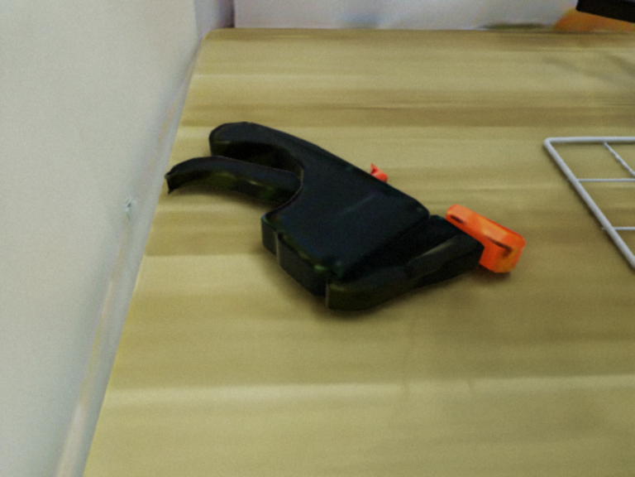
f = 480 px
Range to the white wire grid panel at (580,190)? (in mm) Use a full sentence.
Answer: From the look of it, the white wire grid panel at (580,190) is 312 millimeters from the camera.
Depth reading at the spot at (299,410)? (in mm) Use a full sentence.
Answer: In camera coordinates, the spot at (299,410) has a depth of 199 millimeters.
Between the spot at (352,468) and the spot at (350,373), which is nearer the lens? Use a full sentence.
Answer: In the comparison between the spot at (350,373) and the spot at (352,468), the closer to the camera is the spot at (352,468).
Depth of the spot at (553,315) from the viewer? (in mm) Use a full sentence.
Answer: From the look of it, the spot at (553,315) is 241 millimeters from the camera.
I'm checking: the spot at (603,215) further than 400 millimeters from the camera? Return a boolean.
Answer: False
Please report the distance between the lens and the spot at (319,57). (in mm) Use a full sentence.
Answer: From the viewpoint of this photo, the spot at (319,57) is 465 millimeters away.
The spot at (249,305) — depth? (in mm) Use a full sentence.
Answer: The estimated depth of the spot at (249,305) from the camera is 239 millimeters.
